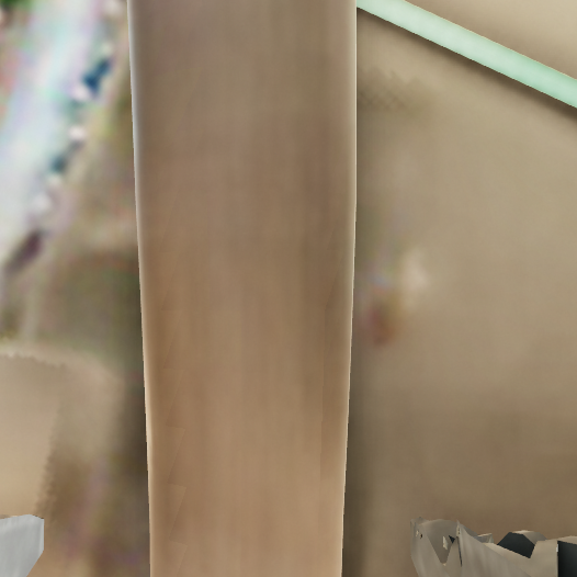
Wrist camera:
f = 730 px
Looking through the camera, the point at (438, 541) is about 9.0 cm away.
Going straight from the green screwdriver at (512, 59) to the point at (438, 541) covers 7.6 cm.
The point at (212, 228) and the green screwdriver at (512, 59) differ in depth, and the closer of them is the point at (212, 228).
